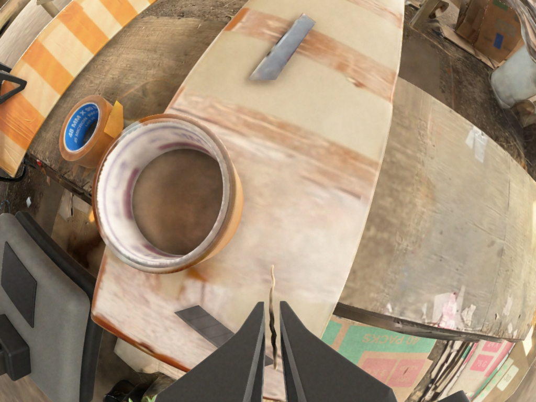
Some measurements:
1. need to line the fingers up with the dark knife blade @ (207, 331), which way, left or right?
left
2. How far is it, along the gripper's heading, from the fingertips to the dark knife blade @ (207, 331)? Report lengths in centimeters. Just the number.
2
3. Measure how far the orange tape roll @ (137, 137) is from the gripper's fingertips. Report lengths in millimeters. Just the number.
123
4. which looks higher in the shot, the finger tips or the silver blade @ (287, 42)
the silver blade @ (287, 42)
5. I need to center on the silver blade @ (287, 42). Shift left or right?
right
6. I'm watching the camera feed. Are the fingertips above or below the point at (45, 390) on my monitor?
above
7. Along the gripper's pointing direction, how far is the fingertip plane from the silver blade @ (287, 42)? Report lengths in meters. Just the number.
0.11
